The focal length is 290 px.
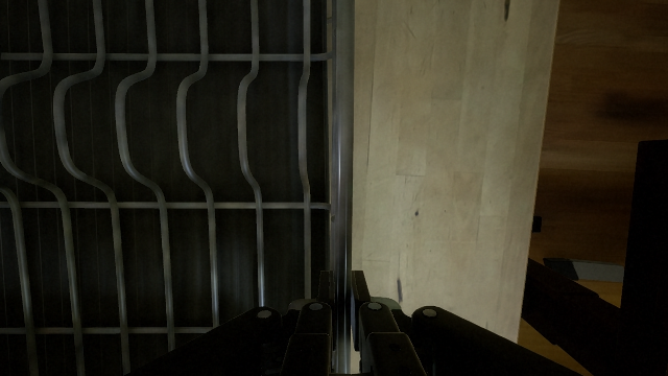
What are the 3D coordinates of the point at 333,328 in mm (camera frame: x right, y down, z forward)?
(0, 56, 118)

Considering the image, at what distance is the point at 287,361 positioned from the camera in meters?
0.075

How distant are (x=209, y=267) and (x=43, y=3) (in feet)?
0.605

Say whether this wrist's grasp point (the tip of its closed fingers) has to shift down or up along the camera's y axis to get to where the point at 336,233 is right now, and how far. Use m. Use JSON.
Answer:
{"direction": "up", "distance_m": 0.035}

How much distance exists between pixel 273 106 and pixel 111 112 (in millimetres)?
109

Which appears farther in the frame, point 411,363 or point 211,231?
point 211,231

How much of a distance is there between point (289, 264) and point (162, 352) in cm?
11.0

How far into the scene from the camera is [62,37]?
195 mm

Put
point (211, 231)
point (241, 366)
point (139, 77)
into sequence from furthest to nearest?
point (211, 231) > point (139, 77) > point (241, 366)

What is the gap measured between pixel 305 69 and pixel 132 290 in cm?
19.3

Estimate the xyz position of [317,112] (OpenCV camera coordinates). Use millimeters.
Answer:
(-11, -51, 199)

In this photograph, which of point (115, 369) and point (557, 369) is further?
point (115, 369)

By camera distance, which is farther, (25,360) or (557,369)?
(25,360)

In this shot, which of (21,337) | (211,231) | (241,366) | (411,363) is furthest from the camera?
(21,337)

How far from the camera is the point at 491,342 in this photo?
89mm

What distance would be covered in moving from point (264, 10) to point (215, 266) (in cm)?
17.1

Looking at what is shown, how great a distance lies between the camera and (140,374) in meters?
0.076

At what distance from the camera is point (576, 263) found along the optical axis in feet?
3.823

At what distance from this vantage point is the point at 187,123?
0.656ft

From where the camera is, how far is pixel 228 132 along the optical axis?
200mm

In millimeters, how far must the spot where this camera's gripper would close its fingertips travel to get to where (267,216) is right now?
78

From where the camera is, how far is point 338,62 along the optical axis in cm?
10.9

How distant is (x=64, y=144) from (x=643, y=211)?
0.511m

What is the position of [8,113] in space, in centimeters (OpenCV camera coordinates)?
(-21.8, -5.0, 19.8)

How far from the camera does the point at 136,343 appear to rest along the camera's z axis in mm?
210

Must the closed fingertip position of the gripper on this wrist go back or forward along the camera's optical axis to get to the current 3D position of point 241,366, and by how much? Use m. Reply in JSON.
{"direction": "back", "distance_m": 0.050}

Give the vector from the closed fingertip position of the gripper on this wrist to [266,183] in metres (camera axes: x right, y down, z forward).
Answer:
(-0.050, -0.057, 0.048)
